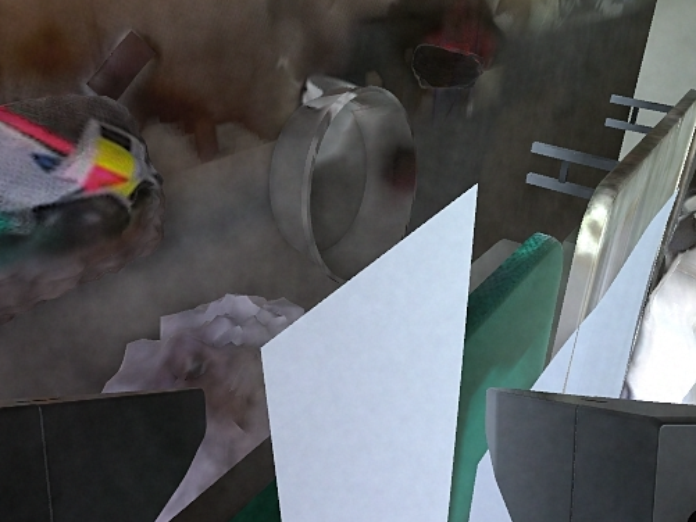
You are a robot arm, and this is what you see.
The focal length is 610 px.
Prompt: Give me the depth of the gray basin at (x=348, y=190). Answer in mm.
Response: 1561 millimetres

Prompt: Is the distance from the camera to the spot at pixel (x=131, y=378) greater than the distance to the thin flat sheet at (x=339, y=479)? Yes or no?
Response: yes

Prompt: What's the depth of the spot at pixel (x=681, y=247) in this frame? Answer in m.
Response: 0.780 metres

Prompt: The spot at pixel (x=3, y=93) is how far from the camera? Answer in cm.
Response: 84.2 centimetres

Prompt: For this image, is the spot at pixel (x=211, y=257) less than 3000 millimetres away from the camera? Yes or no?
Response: yes

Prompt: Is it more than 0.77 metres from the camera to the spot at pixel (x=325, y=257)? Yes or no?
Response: yes

